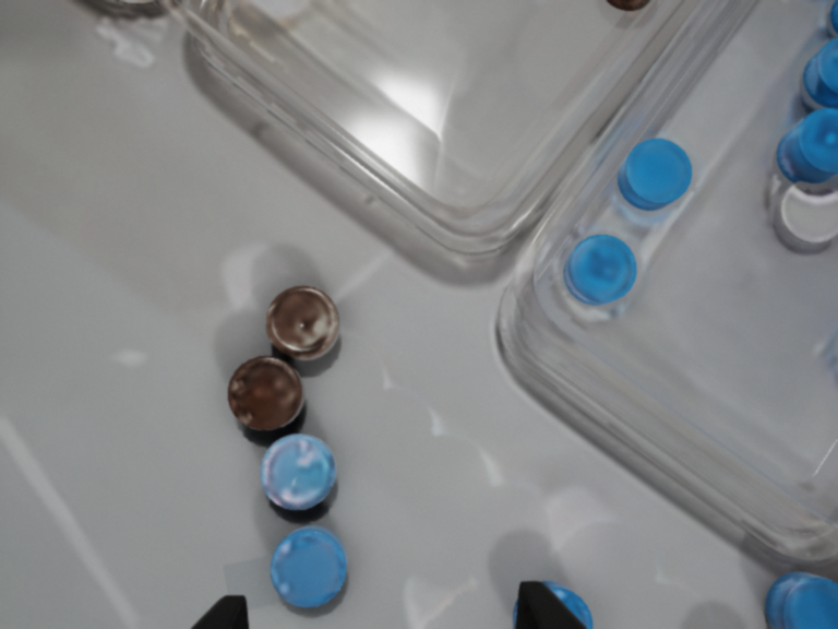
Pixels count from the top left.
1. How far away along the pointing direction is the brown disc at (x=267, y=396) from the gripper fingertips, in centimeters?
10.7 centimeters
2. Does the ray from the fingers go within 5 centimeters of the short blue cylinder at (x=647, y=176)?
no
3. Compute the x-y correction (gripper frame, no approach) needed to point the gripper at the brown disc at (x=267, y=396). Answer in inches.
left 1.3 inches / down 1.0 inches
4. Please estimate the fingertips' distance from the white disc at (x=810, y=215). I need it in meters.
0.184 meters
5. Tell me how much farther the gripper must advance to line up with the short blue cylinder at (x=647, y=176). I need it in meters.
0.139 meters
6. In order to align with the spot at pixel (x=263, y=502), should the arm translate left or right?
left
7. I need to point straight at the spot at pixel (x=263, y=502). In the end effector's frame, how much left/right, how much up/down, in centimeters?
left 3.5 centimeters / down 5.5 centimeters
